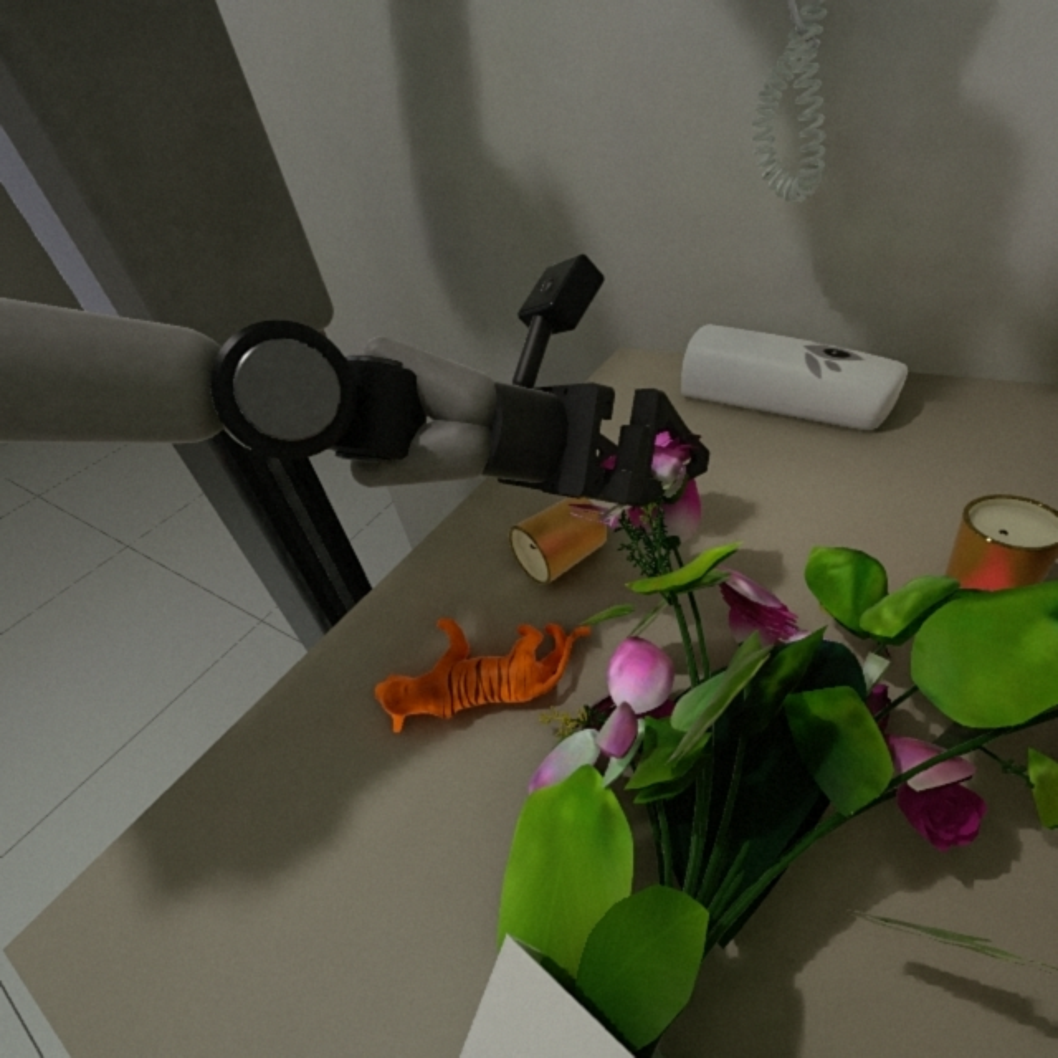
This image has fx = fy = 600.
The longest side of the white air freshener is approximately 199 millimeters.
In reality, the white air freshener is 74 millimeters wide.
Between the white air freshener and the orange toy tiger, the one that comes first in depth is the orange toy tiger.
